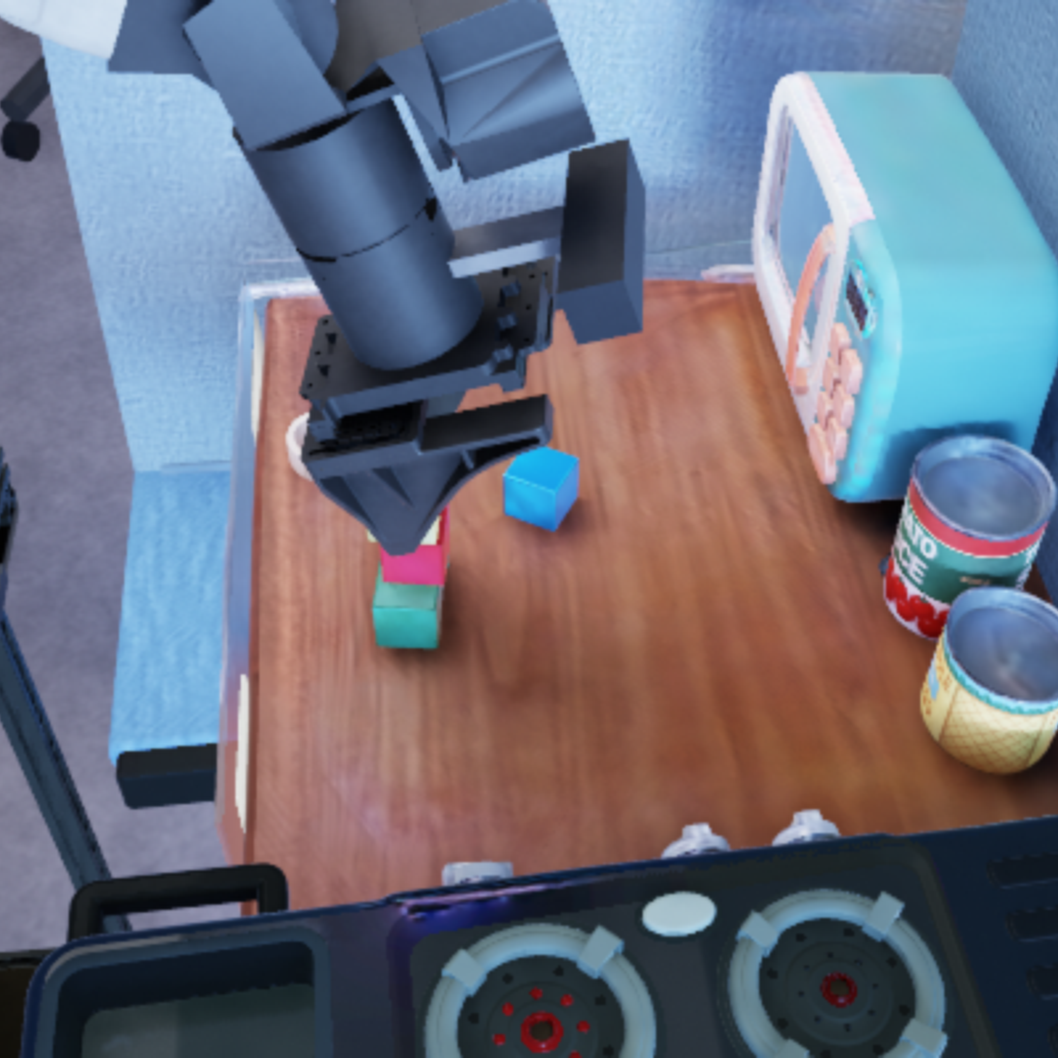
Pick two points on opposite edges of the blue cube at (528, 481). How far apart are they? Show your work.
Physical size ≈ 4.2 cm
Edge pixels: (502, 473), (576, 498)
Apparent size = sqrt((576 - 502)^2 + (498 - 473)^2) = 78 px
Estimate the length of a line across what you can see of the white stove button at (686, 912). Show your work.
Physical size ≈ 2.9 cm
Edge pixels: (643, 920), (716, 908)
Apparent size = sqrt((716 - 643)^2 + (920 - 908)^2) = 74 px
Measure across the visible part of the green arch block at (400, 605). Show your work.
Physical size ≈ 3.2 cm
Edge pixels: (373, 603), (441, 609)
Apparent size = sqrt((441 - 373)^2 + (609 - 603)^2) = 68 px
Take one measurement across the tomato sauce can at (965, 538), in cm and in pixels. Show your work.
Physical size ≈ 10.3 cm
Edge pixels: (931, 639), (999, 439)
Apparent size = sqrt((999 - 931)^2 + (639 - 439)^2) = 211 px
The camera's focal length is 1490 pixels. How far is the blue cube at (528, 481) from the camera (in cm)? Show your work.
Depth = focal length * physical size / apparent size = 1490 * 4.2 / 78 = 80.2 cm
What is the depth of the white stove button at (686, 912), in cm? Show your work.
Depth = focal length * physical size / apparent size = 1490 * 2.9 / 74 = 58.4 cm
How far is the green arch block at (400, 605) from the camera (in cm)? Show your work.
Depth = focal length * physical size / apparent size = 1490 * 3.2 / 68 = 70.1 cm
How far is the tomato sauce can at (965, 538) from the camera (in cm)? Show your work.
Depth = focal length * physical size / apparent size = 1490 * 10.3 / 211 = 72.7 cm
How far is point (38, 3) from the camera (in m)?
0.449
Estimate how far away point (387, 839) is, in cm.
64.2
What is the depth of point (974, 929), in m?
0.584
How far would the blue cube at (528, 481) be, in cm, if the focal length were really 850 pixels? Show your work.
Depth = focal length * physical size / apparent size = 850 * 4.2 / 78 = 45.8 cm
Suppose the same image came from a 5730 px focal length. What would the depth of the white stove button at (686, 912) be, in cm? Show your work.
Depth = focal length * physical size / apparent size = 5730 * 2.9 / 74 = 224.6 cm
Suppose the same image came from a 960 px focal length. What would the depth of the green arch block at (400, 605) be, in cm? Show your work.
Depth = focal length * physical size / apparent size = 960 * 3.2 / 68 = 45.2 cm
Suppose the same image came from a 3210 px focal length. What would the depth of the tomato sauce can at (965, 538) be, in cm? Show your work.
Depth = focal length * physical size / apparent size = 3210 * 10.3 / 211 = 156.7 cm
